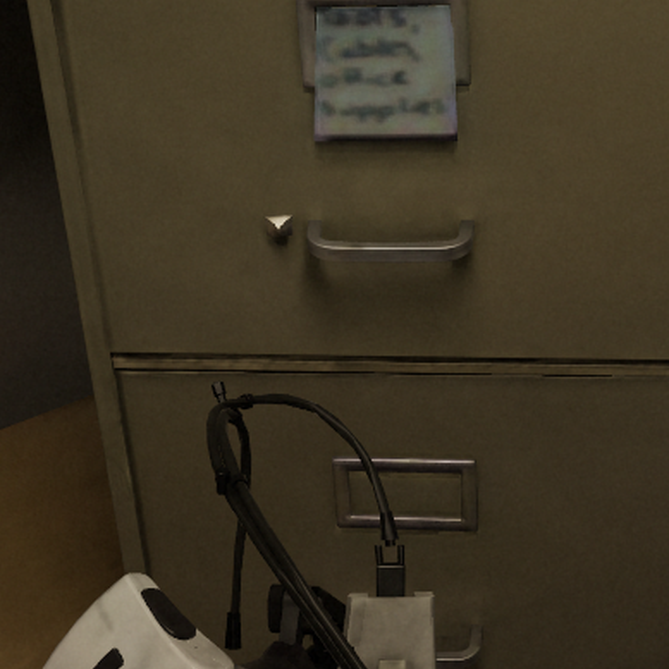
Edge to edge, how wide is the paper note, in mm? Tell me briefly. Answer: The width across the paper note works out to 74 mm.
